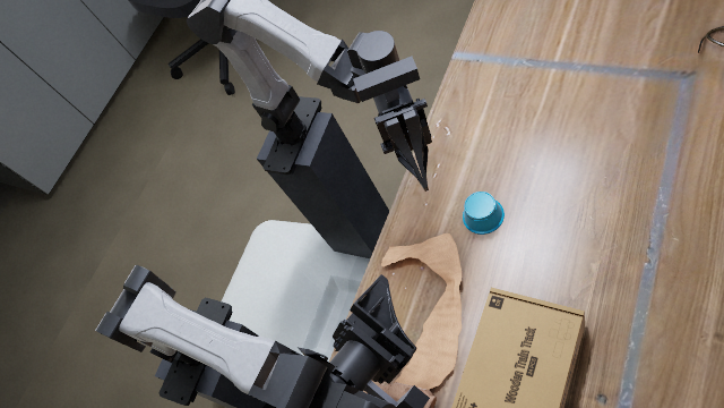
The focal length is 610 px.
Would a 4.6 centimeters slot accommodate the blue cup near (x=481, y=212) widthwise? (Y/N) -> N
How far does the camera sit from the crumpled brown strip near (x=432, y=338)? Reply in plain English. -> The crumpled brown strip near (x=432, y=338) sits about 102.9 centimeters away.
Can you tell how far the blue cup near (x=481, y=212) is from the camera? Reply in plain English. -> It's about 107.2 centimeters away.
